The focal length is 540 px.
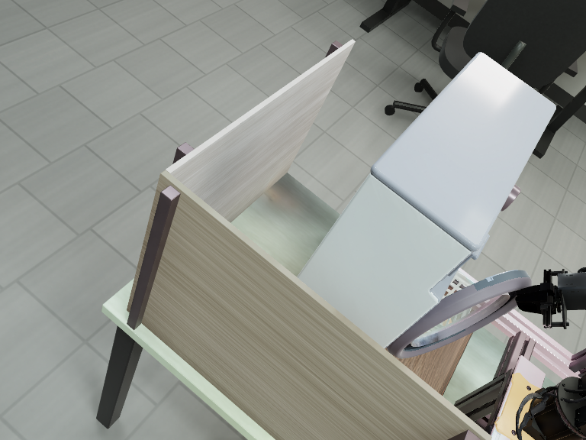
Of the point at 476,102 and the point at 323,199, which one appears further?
the point at 323,199

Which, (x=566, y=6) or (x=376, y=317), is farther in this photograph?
(x=566, y=6)

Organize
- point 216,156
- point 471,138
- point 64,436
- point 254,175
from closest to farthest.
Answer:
point 471,138
point 216,156
point 254,175
point 64,436

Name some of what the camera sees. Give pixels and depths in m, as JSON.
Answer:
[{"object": "washing machine", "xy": [364, 267], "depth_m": 0.675}]

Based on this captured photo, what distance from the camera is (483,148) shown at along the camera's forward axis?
67.6 centimetres

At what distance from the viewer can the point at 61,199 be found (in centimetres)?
197.4

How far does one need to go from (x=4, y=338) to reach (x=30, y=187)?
0.58m

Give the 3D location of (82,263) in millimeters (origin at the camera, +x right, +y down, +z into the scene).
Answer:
(-723, 148, 1860)

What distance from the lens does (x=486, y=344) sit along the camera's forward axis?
1.30 meters

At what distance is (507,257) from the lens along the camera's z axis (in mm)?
2633

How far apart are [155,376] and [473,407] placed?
102.4cm

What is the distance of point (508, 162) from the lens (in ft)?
2.22

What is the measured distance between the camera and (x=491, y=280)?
756mm

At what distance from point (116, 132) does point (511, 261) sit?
1.91 meters

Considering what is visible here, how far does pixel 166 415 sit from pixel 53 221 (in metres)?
0.79

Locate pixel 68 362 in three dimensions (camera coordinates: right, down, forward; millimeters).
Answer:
(-686, 434, 1658)

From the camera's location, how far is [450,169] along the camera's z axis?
627mm

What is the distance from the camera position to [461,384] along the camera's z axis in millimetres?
1206
